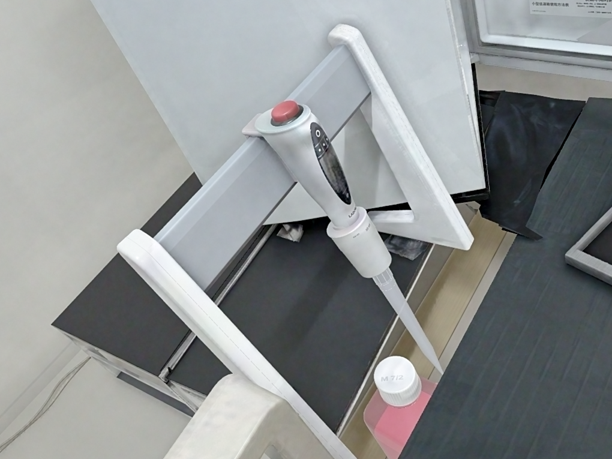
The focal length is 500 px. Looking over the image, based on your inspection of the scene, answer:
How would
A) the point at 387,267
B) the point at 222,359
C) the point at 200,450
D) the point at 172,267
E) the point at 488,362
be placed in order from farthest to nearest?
1. the point at 488,362
2. the point at 387,267
3. the point at 222,359
4. the point at 172,267
5. the point at 200,450

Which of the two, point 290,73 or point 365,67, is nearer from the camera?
point 365,67

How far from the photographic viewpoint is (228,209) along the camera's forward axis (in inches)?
14.60

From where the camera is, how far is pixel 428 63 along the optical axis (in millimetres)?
474

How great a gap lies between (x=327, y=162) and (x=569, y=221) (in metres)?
0.340

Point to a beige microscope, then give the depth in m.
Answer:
(248, 419), 0.272 m

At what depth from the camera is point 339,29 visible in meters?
0.451

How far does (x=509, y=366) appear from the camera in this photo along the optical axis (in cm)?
47.1

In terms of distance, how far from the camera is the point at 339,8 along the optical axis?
452 mm

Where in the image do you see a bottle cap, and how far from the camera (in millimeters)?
(393,372), 479 millimeters

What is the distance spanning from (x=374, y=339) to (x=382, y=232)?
0.161 meters

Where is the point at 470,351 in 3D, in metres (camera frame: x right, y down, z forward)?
(0.163, 0.121, 0.495)

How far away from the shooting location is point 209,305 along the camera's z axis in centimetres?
35.5

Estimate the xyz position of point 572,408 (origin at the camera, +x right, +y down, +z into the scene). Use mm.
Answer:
(227, 152, 427)

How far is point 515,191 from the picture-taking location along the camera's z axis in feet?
2.022

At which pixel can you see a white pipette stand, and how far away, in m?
(245, 192), 0.380 m

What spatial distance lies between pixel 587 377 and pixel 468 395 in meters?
0.104

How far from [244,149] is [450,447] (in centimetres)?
31.0

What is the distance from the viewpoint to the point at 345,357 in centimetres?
54.0

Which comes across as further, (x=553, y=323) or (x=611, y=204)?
(x=611, y=204)
